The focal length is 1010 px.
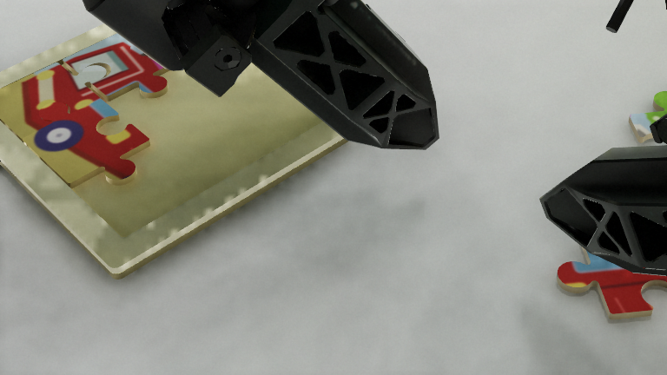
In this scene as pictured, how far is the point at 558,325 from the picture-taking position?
264mm

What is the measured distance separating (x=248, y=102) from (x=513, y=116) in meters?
0.087

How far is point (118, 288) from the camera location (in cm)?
28.1

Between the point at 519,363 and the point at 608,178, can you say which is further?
the point at 519,363

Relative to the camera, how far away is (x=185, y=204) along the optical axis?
297 millimetres

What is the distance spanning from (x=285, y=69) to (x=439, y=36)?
129mm

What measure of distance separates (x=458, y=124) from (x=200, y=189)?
0.086 metres

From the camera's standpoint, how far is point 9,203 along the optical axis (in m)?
0.309

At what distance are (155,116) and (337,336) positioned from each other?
10.9 cm

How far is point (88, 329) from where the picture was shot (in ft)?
0.888

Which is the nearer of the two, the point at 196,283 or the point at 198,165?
the point at 196,283

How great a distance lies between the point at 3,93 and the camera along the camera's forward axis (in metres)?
0.341

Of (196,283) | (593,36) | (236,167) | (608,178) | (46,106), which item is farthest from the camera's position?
(593,36)

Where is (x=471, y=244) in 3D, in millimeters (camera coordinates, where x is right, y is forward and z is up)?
(39, 287, -16)

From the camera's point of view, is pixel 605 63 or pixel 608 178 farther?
pixel 605 63

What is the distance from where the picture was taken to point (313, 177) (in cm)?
31.1

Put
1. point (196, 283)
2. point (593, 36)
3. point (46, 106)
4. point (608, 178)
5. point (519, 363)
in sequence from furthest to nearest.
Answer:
point (593, 36) → point (46, 106) → point (196, 283) → point (519, 363) → point (608, 178)

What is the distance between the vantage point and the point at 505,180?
0.306 m

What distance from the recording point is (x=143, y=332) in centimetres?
26.9

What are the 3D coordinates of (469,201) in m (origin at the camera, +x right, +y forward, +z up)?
(0.040, 0.300, -0.004)

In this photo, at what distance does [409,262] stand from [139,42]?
0.321 ft

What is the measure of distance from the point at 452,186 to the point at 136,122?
0.105 meters

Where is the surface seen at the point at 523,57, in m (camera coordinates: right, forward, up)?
(0.066, 0.352, 0.045)
